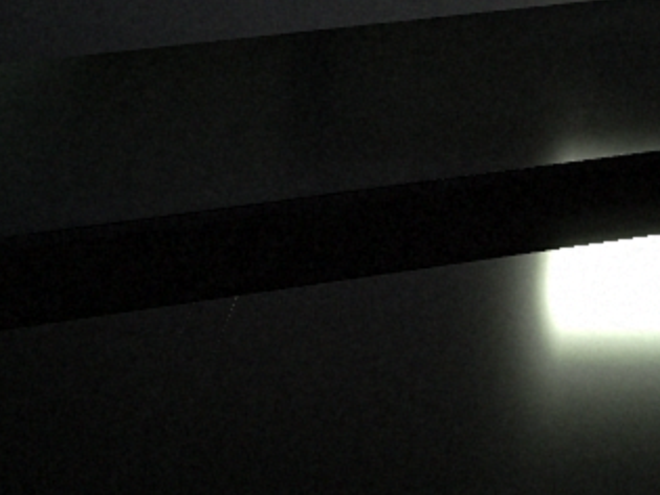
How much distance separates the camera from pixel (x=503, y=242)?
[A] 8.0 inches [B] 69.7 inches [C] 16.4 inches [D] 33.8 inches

[C] 16.4 inches

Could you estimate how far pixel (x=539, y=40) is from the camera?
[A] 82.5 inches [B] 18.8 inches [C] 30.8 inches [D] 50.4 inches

[B] 18.8 inches

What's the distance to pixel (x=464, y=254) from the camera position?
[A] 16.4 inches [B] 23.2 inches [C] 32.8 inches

[A] 16.4 inches

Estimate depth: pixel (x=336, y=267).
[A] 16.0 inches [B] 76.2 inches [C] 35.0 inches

[A] 16.0 inches

